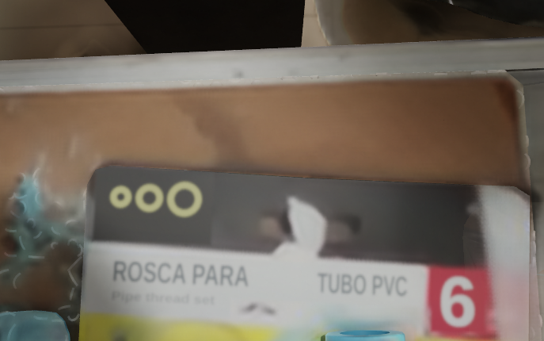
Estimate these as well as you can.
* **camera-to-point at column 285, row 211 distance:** 155 mm
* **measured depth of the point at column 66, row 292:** 157 mm
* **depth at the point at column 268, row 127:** 160 mm
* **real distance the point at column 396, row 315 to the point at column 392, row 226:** 25 mm
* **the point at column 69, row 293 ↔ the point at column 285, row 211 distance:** 69 mm
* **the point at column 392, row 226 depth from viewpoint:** 154 mm
